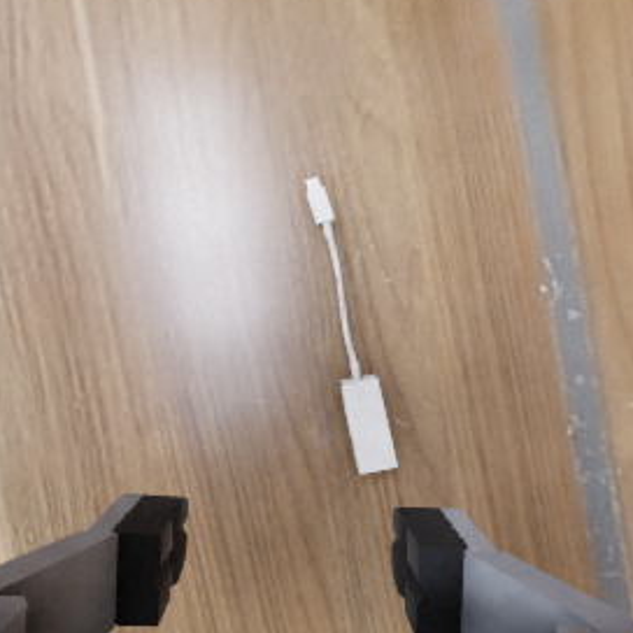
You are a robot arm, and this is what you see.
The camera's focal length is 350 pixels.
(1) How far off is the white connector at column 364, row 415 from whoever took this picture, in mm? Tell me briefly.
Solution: In camera coordinates, the white connector at column 364, row 415 has a depth of 193 millimetres.
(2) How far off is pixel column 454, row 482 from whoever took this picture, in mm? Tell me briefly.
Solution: In camera coordinates, pixel column 454, row 482 has a depth of 214 millimetres.
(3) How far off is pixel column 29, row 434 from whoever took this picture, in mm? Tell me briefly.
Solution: In camera coordinates, pixel column 29, row 434 has a depth of 194 millimetres.
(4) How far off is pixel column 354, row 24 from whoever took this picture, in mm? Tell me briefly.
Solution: In camera coordinates, pixel column 354, row 24 has a depth of 205 millimetres.
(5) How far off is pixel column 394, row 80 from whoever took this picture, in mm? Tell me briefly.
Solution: In camera coordinates, pixel column 394, row 80 has a depth of 207 millimetres.
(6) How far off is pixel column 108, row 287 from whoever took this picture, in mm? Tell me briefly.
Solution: In camera coordinates, pixel column 108, row 287 has a depth of 196 millimetres.
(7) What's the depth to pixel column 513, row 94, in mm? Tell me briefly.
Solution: Measured from the camera, pixel column 513, row 94 is 212 millimetres away.
